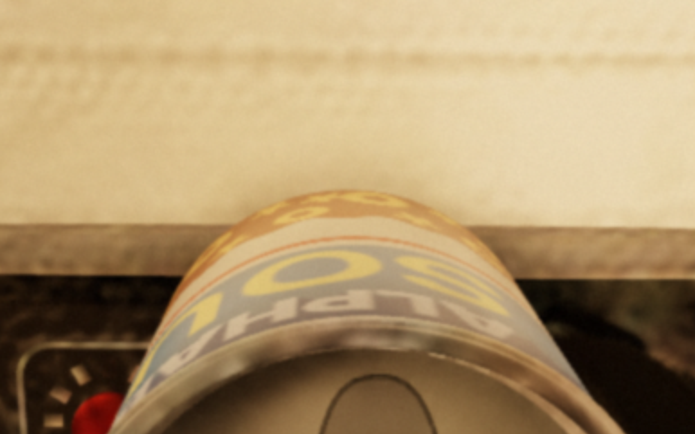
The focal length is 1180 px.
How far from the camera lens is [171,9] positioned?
18.7 cm

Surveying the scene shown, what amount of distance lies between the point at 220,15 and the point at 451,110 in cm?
4.0

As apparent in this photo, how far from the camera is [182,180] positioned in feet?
0.631

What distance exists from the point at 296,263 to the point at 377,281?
0.60 inches

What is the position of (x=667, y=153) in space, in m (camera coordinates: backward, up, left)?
(-0.193, 0.010, -0.052)

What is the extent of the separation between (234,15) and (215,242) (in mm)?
36

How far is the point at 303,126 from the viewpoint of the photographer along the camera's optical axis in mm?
191

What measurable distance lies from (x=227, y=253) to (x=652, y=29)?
0.077 meters

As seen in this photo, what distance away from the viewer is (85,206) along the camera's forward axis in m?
0.193

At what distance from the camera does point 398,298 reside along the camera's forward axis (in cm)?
12.3

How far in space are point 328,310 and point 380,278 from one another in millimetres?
14

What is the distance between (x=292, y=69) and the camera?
189mm

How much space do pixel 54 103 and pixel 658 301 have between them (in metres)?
0.103

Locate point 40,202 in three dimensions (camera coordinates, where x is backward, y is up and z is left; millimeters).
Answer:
(-192, 2, 50)

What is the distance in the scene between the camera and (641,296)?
19.3cm

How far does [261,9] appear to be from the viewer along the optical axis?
188mm

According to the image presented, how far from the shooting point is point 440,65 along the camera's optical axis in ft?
0.623

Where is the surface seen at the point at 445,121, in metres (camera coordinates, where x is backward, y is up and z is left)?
(-0.192, 0.015, -0.016)
